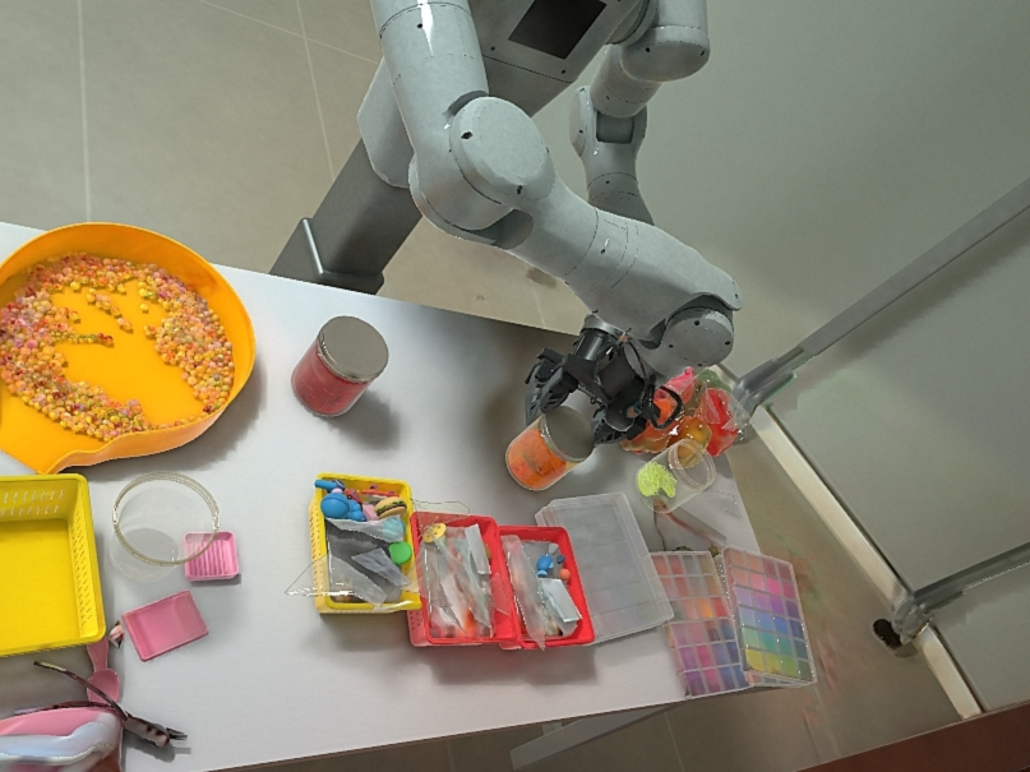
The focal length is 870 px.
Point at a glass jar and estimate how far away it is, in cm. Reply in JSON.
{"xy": [317, 397], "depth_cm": 102.0}
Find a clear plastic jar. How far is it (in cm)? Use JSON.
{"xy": [678, 474], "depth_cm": 126.3}
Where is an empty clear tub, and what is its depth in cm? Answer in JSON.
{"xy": [166, 503], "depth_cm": 83.8}
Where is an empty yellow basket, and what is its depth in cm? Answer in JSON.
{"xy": [47, 585], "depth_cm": 78.2}
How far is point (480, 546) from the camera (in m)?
1.013
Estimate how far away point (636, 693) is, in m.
1.122
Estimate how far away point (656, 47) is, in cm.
107.2
